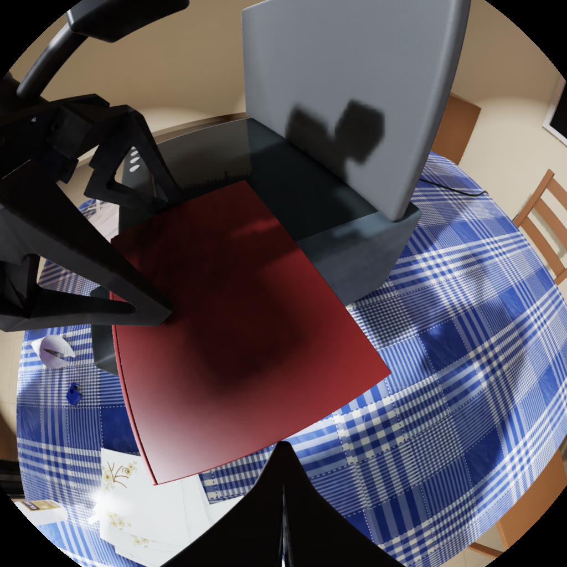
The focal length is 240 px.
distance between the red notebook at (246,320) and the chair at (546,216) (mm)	1265
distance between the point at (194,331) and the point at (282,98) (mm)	294
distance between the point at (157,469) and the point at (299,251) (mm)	117
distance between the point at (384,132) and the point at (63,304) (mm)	221
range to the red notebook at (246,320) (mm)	98
